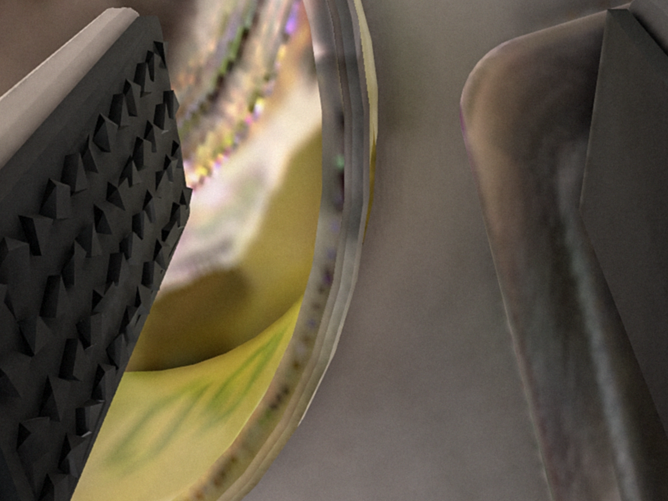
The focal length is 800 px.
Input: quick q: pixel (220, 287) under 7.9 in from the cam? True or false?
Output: true
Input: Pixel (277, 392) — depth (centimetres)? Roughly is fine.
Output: 8
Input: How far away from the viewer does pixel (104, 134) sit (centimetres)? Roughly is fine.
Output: 7
